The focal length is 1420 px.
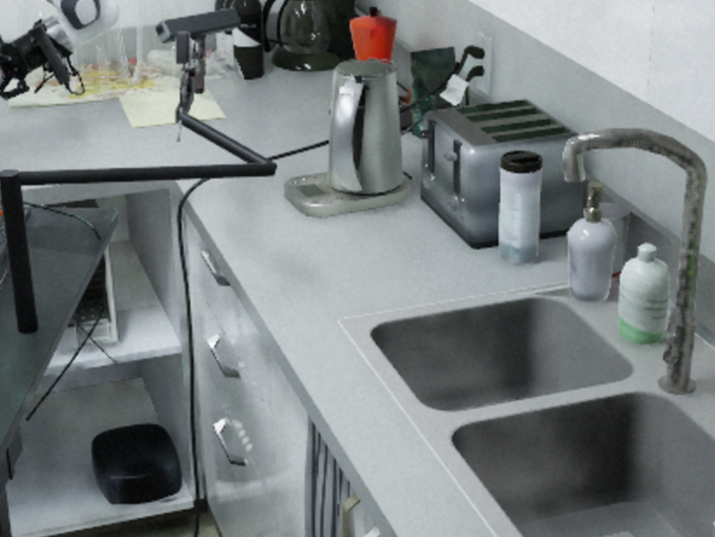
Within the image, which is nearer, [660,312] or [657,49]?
[657,49]

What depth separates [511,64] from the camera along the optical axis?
2.788m

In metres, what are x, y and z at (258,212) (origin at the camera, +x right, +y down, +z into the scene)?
(-0.186, -0.106, 2.662)

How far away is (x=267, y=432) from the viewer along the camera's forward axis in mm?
2477

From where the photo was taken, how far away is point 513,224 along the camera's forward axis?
239.5 cm

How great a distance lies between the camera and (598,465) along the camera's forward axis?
80.66 inches

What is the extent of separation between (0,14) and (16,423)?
173.9 cm

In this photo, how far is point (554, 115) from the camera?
2.637m

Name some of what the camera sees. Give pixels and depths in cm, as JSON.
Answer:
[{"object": "soap dispenser", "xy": [586, 265], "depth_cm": 225.6}, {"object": "black rounded appliance", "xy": [151, 449], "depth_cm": 328.5}, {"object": "silver electric kettle", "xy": [354, 122], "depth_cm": 254.2}]

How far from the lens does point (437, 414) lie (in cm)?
197.1

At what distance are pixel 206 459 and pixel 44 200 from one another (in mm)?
715

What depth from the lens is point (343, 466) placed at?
1.909 m

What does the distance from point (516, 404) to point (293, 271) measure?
1.871 feet

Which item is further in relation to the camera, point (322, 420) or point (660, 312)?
point (660, 312)

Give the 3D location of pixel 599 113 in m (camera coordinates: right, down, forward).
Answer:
(0.419, -0.268, 2.467)

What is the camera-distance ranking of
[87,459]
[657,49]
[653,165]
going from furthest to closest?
[87,459]
[653,165]
[657,49]

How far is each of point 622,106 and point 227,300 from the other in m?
0.802

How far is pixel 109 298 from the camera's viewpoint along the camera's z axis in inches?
118.48
